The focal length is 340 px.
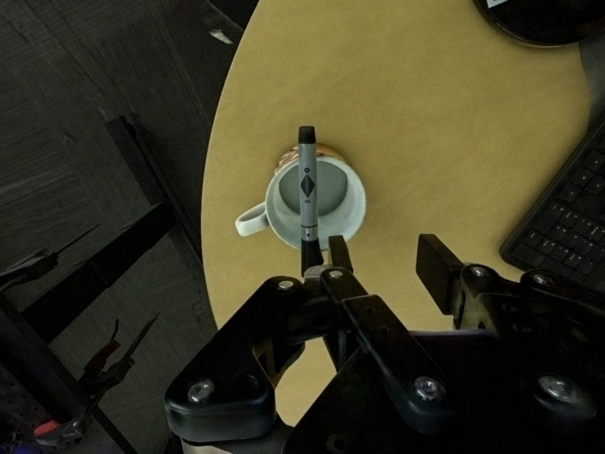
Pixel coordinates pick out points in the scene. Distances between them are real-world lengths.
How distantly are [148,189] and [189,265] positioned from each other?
28.5 cm

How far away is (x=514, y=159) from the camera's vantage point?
0.382m

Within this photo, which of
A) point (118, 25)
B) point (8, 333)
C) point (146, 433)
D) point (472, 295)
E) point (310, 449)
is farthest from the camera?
point (146, 433)

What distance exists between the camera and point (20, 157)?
1098mm

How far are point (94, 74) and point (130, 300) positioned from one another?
794mm

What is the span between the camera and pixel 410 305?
45.1 cm

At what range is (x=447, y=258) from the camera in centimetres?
13.6

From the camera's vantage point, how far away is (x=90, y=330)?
134.6cm

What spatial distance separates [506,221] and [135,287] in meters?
1.258

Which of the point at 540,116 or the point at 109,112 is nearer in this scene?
the point at 540,116

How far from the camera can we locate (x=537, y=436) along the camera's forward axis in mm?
64

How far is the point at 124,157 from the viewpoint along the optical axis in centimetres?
101.9

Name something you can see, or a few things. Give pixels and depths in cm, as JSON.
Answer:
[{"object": "marker", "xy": [308, 222], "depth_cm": 29.3}]

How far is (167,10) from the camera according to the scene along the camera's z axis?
949 mm

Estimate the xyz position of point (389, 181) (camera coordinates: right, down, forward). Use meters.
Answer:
(0.101, -0.053, 0.391)

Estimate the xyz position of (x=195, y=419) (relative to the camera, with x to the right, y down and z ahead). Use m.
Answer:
(-0.022, 0.039, 0.068)

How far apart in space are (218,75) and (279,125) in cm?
76.3

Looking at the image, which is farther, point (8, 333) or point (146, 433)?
point (146, 433)
